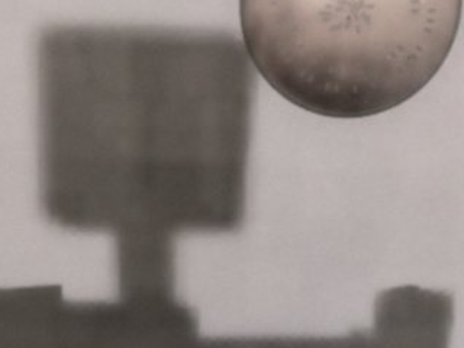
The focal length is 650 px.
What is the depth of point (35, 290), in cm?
17.2
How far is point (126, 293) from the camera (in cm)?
17.5
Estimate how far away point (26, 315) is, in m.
0.175
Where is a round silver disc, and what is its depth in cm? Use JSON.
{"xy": [355, 2], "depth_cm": 14.9}
